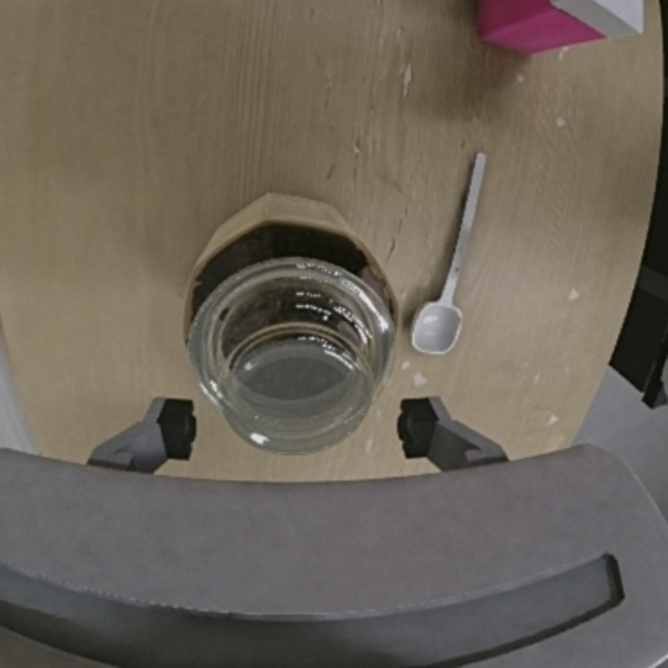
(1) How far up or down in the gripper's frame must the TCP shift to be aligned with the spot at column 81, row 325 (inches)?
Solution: down: 2.1 in
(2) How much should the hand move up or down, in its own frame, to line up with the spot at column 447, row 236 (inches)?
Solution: up: 1.0 in
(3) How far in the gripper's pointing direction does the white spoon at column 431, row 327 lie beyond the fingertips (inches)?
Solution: approx. 7.2 in
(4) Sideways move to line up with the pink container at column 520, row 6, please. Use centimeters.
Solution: right: 15.1 cm
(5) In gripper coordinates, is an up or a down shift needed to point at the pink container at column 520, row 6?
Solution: up
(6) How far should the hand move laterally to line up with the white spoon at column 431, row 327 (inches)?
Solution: right: 4.9 in
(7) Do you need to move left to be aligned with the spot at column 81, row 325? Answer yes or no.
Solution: yes
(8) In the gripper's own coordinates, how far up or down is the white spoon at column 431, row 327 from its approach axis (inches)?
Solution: down: 2.3 in
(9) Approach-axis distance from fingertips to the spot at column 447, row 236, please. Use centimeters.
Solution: approx. 18.4 cm
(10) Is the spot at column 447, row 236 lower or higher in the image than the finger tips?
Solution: higher
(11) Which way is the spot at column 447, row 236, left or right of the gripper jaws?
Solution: right
